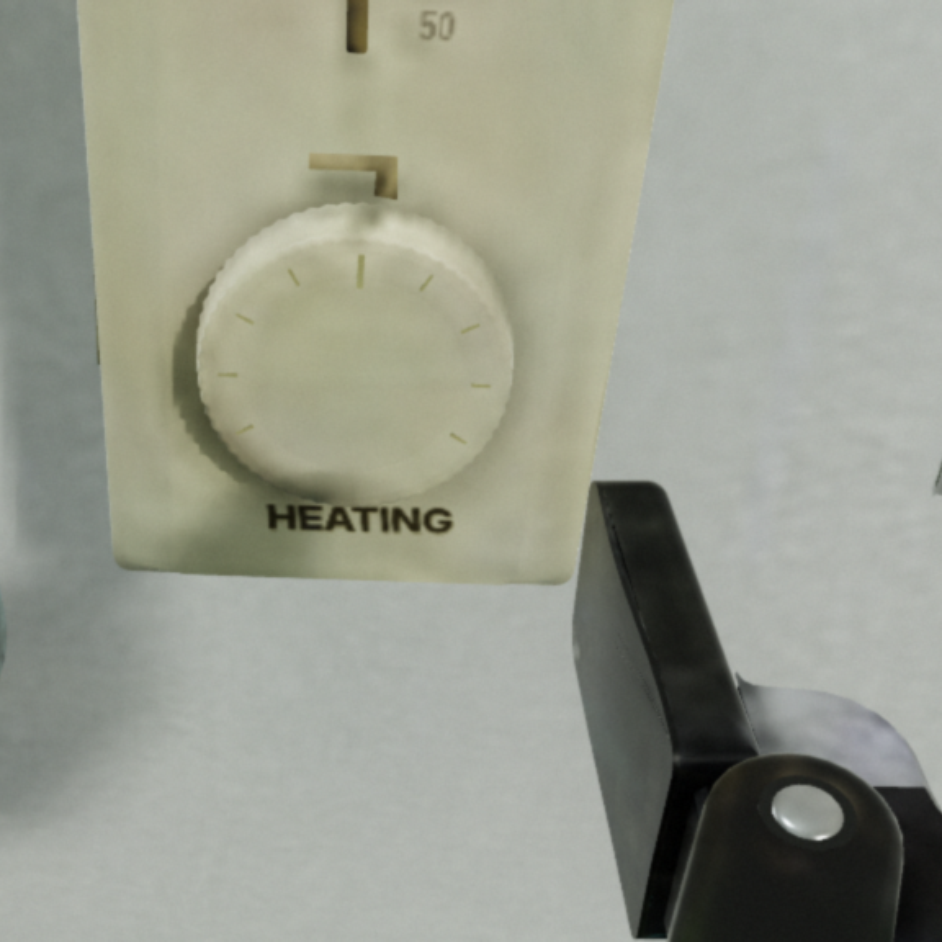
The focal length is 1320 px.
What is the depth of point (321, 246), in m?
0.158
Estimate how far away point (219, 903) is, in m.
0.300
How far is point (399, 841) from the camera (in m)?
0.287
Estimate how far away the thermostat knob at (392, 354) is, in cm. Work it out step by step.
Real size ~ 4.0 cm
Edge pixels: (196, 354), (513, 354)
Size in the image = 513 - 196 = 317 px
Depth = focal length * real size / size in the image = 1320 * 4.0 / 317 = 16.7 cm
